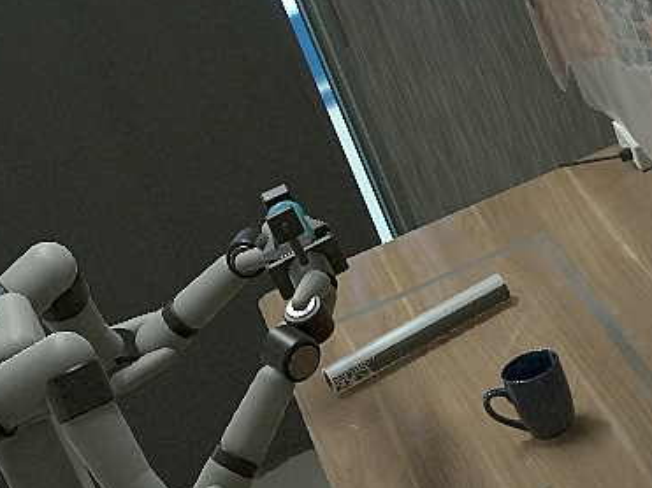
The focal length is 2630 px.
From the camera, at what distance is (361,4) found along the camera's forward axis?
5.485 metres

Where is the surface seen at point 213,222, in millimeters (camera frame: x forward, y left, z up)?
(5557, 238, 46)

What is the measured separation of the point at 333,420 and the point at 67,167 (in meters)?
1.675

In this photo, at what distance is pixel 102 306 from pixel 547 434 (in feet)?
6.914

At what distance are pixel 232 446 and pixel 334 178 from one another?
6.995 ft

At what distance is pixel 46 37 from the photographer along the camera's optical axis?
5337 mm

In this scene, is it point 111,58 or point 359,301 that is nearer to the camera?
point 359,301

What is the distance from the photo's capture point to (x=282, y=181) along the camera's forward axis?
5.539 m

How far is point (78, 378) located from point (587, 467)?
27.30 inches

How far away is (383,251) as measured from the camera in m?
4.405

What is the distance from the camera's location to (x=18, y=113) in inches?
212.84

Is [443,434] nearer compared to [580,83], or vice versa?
[443,434]

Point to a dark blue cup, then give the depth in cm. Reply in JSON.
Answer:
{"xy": [538, 399], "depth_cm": 360.2}

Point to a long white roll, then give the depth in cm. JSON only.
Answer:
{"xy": [364, 358], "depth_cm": 399.4}

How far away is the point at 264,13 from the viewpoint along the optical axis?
5.409 metres

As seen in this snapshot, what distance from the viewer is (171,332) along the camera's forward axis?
4.005 meters

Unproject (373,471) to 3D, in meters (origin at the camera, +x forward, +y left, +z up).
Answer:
(3.754, -0.068, -0.324)

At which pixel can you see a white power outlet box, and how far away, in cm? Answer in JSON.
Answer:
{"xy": [640, 158], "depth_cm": 428.5}

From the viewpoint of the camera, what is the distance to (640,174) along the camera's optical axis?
4296 mm

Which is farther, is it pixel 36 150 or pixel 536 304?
pixel 36 150
